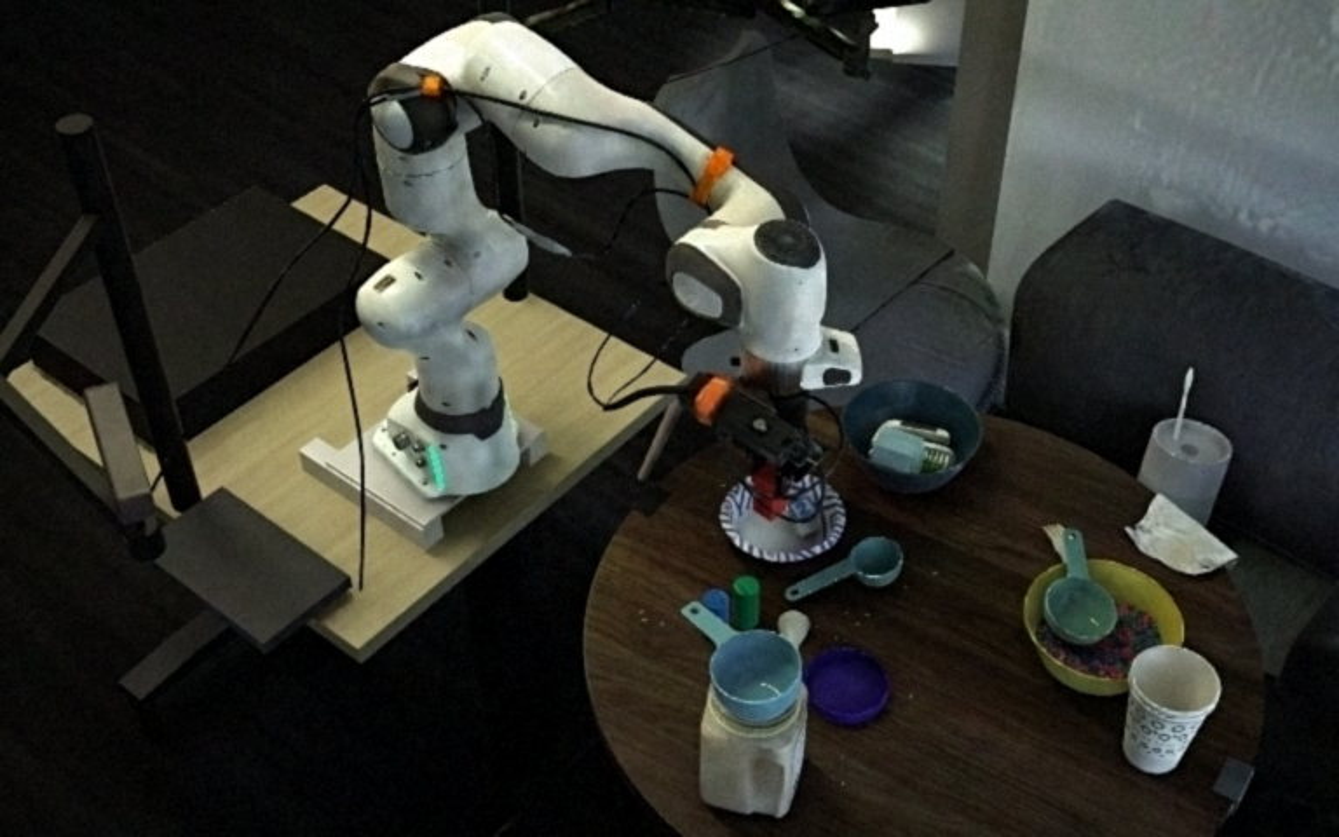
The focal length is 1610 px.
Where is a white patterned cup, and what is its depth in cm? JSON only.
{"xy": [1170, 675], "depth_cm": 170.4}
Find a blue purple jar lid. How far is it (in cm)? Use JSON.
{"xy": [862, 693], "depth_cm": 178.9}
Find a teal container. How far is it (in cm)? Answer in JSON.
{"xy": [771, 677], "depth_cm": 163.6}
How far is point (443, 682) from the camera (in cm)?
315.8
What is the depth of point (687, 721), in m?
1.766
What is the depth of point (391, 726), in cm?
308.2
